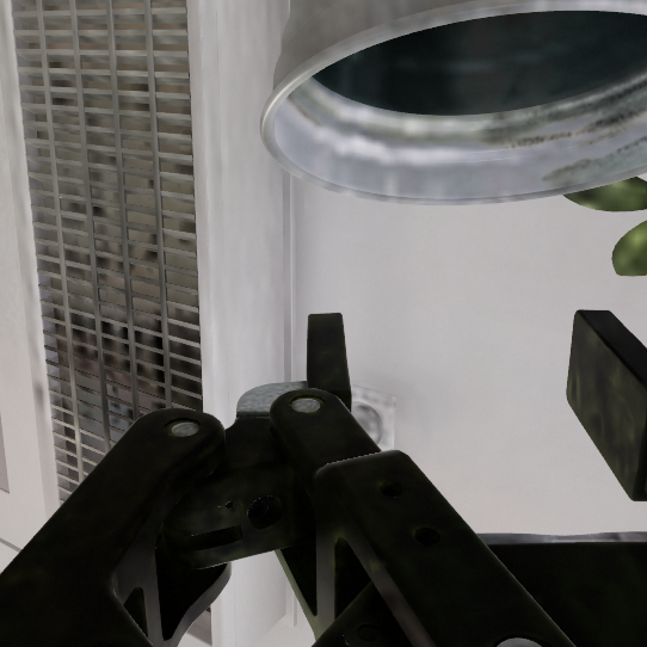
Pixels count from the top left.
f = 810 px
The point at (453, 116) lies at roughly 8 inches from the camera.
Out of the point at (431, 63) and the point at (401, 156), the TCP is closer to the point at (401, 156).
